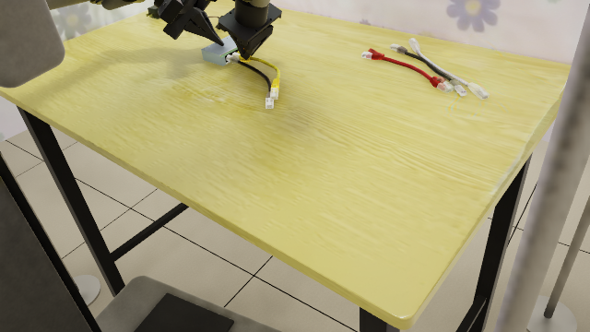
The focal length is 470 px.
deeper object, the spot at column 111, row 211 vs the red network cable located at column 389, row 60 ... The spot at column 111, row 211
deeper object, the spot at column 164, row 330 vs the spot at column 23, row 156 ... The spot at column 23, row 156
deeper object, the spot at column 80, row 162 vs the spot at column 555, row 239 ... The spot at column 80, row 162
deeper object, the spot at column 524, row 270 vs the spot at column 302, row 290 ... The spot at column 302, row 290
